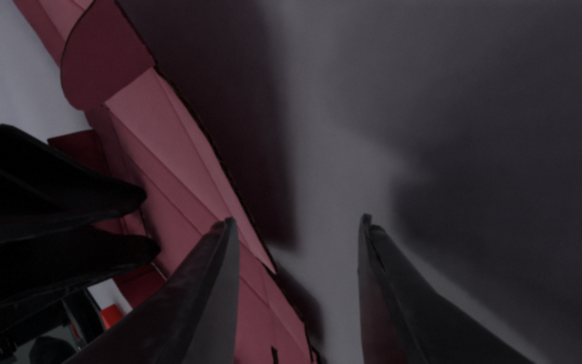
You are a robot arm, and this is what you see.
The distance between the lens and point (111, 154) is 0.33 meters.
In camera coordinates, point (544, 44) has a depth of 0.09 meters.
A straight line from point (227, 133) to point (38, 54) would be 0.24 meters long.
